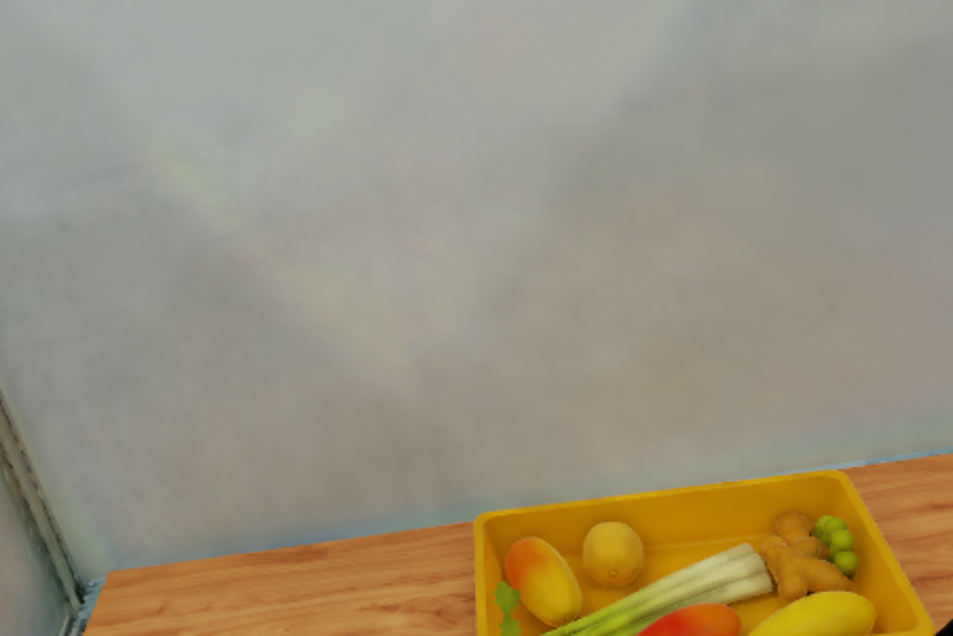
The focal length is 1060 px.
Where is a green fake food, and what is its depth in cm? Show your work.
Pixel: (827, 527)
Endpoints: (823, 515), (854, 576)
Apparent size = sqrt((854 - 823)^2 + (576 - 515)^2) = 68 px
Actual size: about 6.8 cm
Distance = focal length * actual size / apparent size = 1060 * 6.8 / 68 = 106.0 cm
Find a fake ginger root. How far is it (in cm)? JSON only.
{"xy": [801, 550], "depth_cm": 104.1}
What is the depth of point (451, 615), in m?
1.12
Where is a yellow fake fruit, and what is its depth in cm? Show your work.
Pixel: (601, 548)
Endpoints: (612, 521), (612, 584)
Apparent size = 584 - 521 = 63 px
Actual size: about 6.5 cm
Distance = focal length * actual size / apparent size = 1060 * 6.5 / 63 = 109.4 cm
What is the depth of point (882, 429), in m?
1.21
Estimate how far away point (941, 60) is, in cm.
100.8
